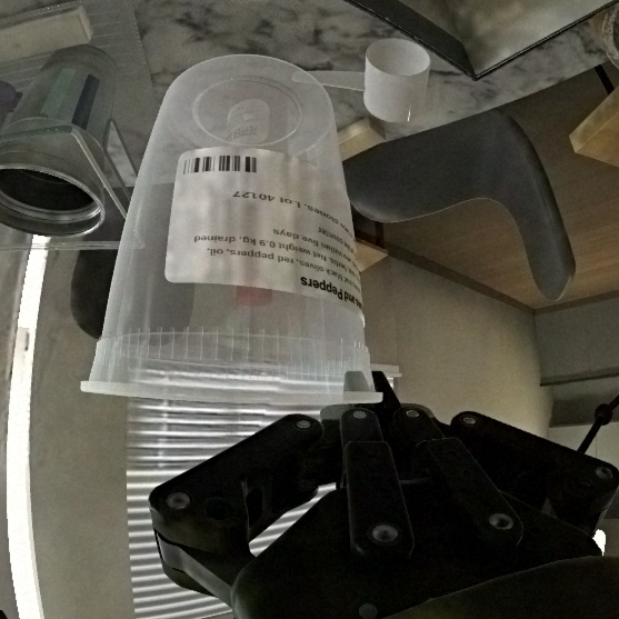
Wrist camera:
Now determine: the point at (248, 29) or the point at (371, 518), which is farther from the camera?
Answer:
the point at (248, 29)
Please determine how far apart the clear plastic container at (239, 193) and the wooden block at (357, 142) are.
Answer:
26.0 centimeters
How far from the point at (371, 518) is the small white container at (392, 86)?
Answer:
25.5 centimeters
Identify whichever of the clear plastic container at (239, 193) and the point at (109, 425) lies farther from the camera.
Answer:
the point at (109, 425)
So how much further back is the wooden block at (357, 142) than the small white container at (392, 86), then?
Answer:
10.6 centimeters
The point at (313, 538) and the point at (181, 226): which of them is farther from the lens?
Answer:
the point at (181, 226)
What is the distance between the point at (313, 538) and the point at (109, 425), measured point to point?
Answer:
137.6 centimeters
